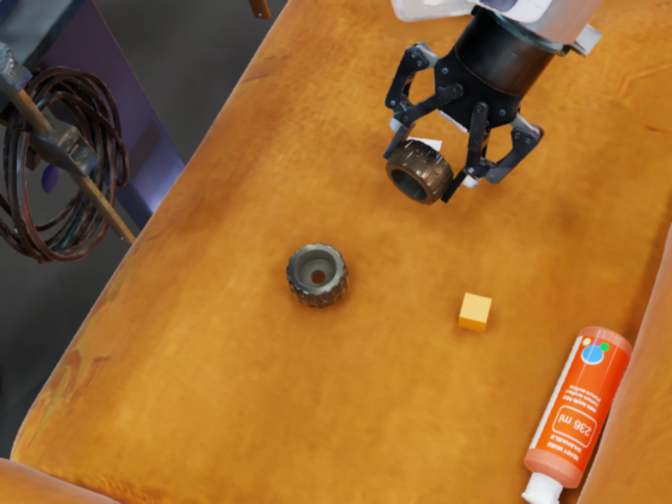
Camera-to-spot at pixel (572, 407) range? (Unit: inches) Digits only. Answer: 26.6
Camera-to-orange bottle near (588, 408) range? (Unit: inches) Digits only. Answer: 26.5
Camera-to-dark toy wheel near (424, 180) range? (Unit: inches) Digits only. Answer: 28.0
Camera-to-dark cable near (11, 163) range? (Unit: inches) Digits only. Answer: 23.6
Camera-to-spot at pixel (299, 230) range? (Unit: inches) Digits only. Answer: 32.6
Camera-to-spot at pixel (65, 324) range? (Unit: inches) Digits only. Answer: 52.2
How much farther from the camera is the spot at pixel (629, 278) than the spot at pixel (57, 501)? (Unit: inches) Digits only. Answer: 4.7
